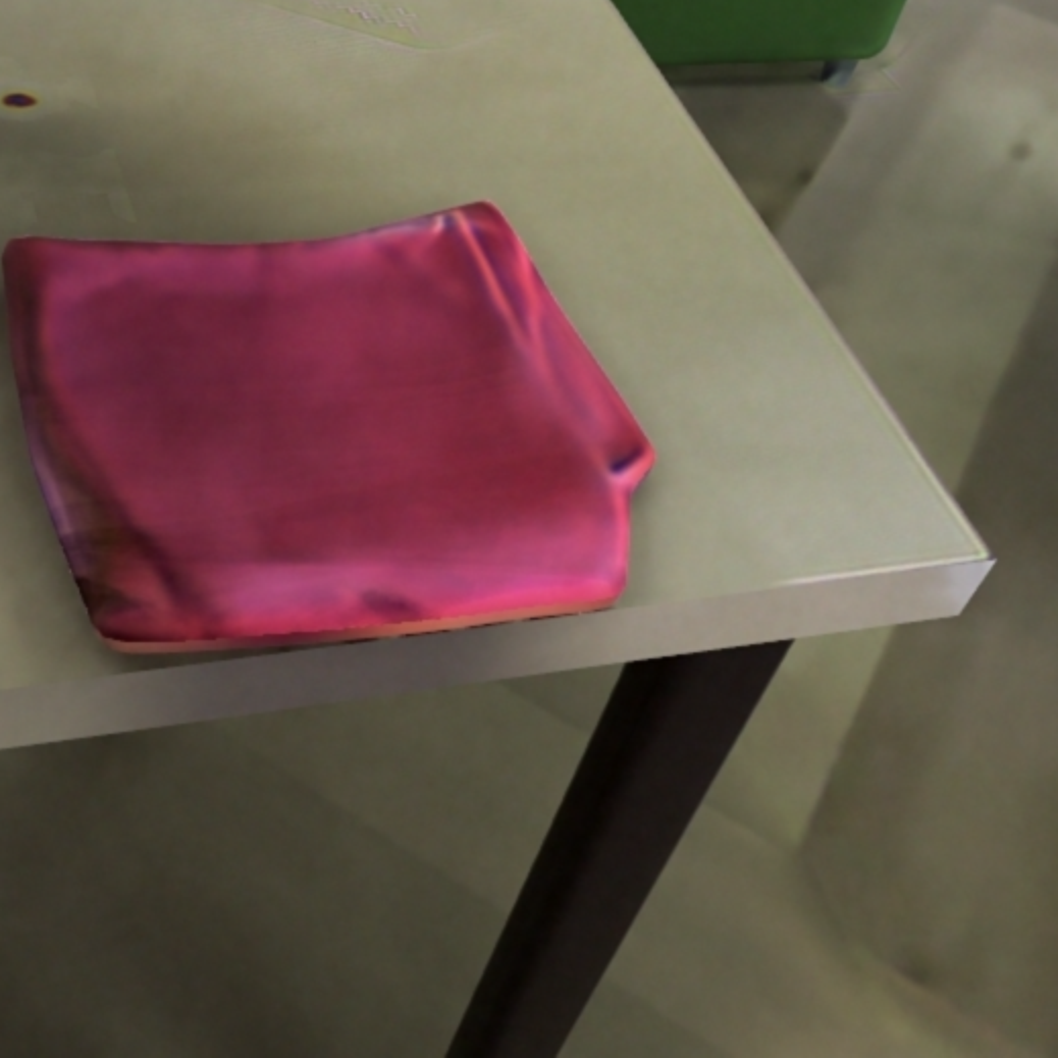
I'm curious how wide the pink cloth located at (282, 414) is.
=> 16.5 cm
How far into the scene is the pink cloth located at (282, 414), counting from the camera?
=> 40.0 cm
